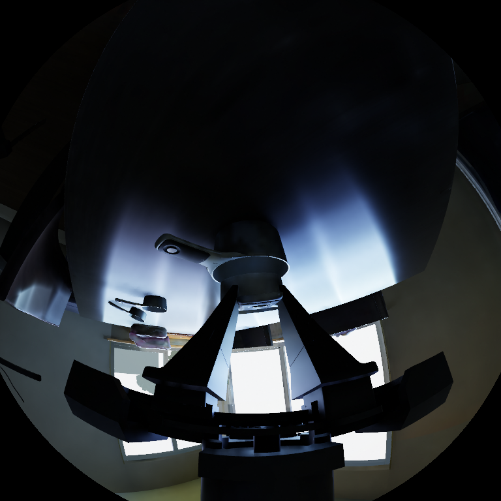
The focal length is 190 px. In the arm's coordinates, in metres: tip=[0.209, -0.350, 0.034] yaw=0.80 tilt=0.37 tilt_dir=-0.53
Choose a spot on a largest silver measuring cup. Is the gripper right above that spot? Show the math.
Largest silver measuring cup: at (257, 237)
Spot straight below the gripper: (249, 194)
Gap right in the picture ≈ 0.006 m
Gap up in the picture ≈ -0.035 m
Picture right, in the arm's axes = (cos(yaw), sin(yaw)) = (cos(0.80), sin(0.80)) = (0.697, 0.717)
Picture up, in the arm's axes = (-sin(yaw), cos(yaw)) = (-0.717, 0.697)
Move = gap right * picture right + gap up * picture up = 0.006 * (0.697, 0.717) + (-0.035) * (-0.717, 0.697) = (0.029, -0.020) m
New position = tip + move = (0.209, -0.350) + (0.029, -0.020) = (0.238, -0.370) m
Length of the move = sqrt(0.029^2 + (-0.020)^2) = 0.035 m
Lined up (within 0.02 m)? 0.035 >= 0.02, so no
